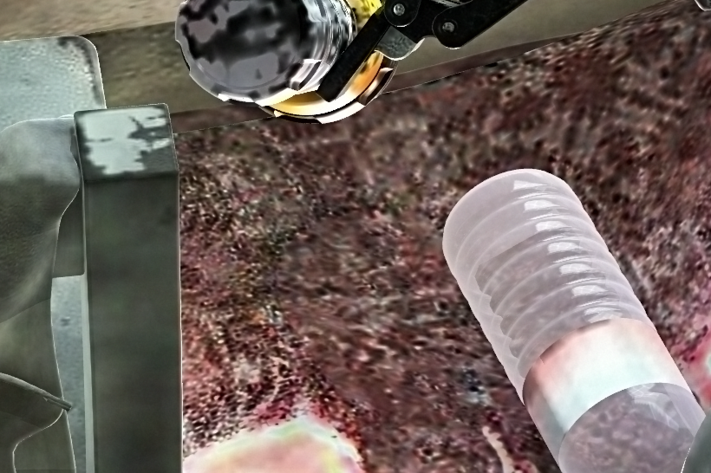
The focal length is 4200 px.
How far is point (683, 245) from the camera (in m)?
1.76
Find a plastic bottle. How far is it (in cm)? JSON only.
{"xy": [625, 381], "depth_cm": 168.6}
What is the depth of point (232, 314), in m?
1.77
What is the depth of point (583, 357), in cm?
169.8
